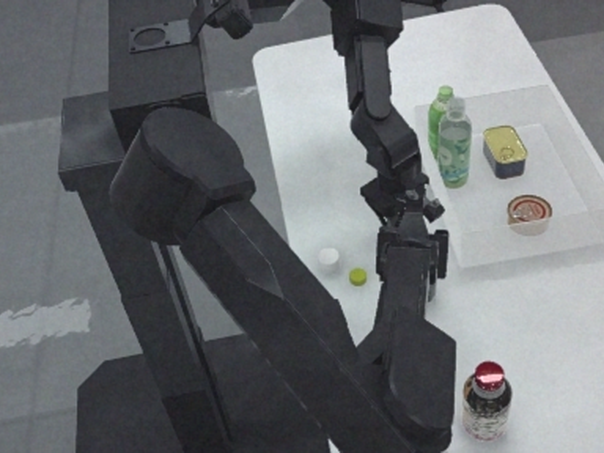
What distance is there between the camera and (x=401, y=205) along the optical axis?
134.3 centimetres

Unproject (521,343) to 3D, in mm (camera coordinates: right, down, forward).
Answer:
(338, 181, 1263)

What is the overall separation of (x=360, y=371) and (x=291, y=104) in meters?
1.006

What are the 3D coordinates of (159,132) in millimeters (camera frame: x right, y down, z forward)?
(-152, -100, 884)

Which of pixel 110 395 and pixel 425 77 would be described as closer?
pixel 425 77

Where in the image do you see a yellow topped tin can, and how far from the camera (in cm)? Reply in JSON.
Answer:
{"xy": [505, 140], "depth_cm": 151.3}

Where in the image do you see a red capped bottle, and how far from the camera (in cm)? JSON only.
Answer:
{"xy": [491, 423], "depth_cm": 111.2}

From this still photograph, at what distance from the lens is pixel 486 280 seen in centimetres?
135.3

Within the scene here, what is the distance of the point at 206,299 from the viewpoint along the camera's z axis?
2.373 meters

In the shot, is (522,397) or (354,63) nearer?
(522,397)

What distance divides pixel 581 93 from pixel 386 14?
1734mm

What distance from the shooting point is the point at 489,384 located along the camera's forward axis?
1068mm

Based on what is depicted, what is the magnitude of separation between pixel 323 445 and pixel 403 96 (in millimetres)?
757

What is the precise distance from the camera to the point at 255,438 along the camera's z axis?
1.786m

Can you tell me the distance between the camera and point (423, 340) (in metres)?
0.873

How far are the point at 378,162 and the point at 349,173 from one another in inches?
10.88

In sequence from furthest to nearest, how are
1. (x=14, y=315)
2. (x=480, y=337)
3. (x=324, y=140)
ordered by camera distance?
(x=14, y=315) > (x=324, y=140) > (x=480, y=337)

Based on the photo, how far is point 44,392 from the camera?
2214 millimetres

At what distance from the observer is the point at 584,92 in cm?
283.1
